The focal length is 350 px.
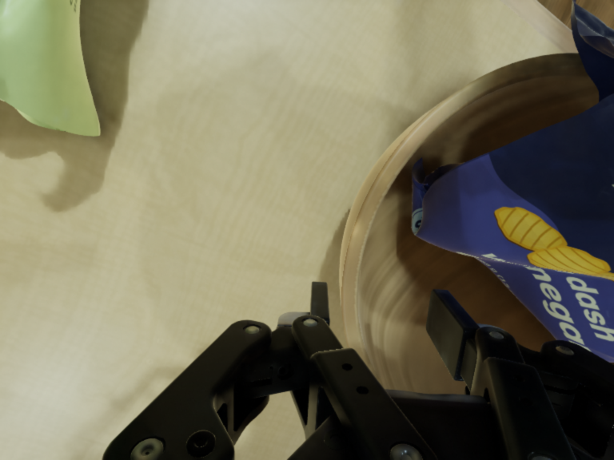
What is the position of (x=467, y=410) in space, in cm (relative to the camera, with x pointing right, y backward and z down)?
(3.9, -8.6, 4.4)

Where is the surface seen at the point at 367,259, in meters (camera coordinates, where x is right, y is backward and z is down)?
(0.053, -0.311, 0.026)

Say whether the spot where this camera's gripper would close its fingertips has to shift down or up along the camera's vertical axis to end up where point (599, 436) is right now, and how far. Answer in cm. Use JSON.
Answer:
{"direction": "down", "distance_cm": 2.7}

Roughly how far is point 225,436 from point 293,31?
0.30 metres

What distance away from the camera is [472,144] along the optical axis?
305mm

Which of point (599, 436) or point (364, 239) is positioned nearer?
point (599, 436)

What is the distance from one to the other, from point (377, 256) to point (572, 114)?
0.591ft

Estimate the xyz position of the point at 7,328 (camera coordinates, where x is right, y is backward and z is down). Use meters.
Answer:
(-0.257, -0.304, 0.085)

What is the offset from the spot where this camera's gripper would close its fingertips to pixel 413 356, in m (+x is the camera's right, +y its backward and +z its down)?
(0.062, -0.147, 0.078)

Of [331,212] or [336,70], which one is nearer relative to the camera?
[336,70]

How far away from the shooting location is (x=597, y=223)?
0.16 metres

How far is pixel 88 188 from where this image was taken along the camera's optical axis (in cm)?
28.9

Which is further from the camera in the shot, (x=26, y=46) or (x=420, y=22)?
(x=420, y=22)

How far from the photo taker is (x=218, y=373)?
9.0 cm

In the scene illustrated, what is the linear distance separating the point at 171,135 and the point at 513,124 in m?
0.28

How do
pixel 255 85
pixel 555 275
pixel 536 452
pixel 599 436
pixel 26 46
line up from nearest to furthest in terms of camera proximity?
pixel 536 452 < pixel 599 436 < pixel 26 46 < pixel 555 275 < pixel 255 85

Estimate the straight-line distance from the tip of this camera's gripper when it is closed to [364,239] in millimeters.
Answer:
48

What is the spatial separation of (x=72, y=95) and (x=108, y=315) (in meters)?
0.19

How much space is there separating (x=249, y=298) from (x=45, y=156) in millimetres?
203

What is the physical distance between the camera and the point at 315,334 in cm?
11.0

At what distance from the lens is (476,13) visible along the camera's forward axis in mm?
311

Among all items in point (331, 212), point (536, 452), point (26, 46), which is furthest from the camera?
point (331, 212)

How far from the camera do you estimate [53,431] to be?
0.33 meters

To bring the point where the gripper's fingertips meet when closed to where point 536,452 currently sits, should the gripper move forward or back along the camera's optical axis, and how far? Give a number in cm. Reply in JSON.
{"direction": "back", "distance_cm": 9.9}

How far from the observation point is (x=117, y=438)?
0.07 meters

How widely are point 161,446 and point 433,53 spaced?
1.131ft

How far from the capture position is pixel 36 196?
0.929ft
